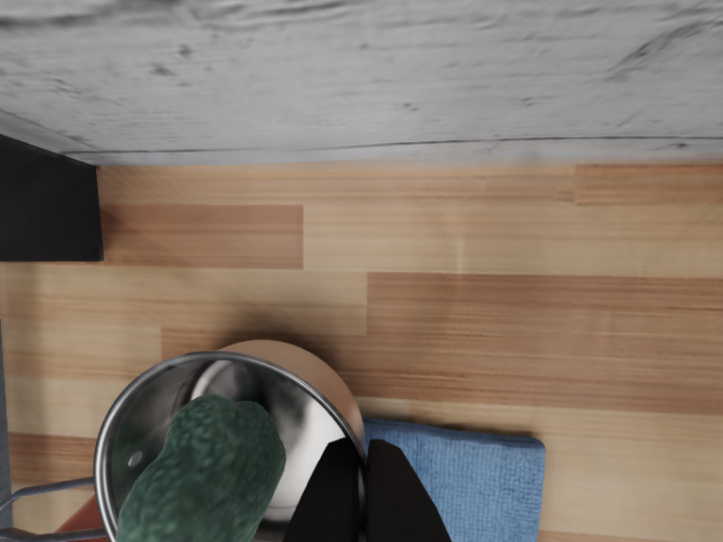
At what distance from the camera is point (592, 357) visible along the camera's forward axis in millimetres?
104

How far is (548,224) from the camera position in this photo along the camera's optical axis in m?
0.103

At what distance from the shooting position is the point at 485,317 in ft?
0.349

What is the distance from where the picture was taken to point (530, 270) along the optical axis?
0.104 metres

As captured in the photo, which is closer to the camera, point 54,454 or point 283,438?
point 283,438

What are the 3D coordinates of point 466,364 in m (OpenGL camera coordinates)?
(0.049, -0.044, -0.108)

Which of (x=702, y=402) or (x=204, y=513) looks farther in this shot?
(x=702, y=402)

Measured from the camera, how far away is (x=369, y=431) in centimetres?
10.5

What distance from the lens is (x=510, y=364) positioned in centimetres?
10.7

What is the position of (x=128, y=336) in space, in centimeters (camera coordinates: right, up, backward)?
(-11.9, -3.3, -11.8)

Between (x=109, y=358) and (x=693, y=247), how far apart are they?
0.915ft

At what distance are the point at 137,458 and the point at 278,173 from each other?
0.128 m

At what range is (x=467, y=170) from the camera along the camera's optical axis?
0.104 meters

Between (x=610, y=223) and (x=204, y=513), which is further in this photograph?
(x=610, y=223)

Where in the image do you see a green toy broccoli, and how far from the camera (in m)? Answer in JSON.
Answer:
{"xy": [182, 499], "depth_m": 0.061}

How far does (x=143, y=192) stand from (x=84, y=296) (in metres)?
0.063

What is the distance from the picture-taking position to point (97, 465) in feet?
0.257

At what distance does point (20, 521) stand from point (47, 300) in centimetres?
12.6
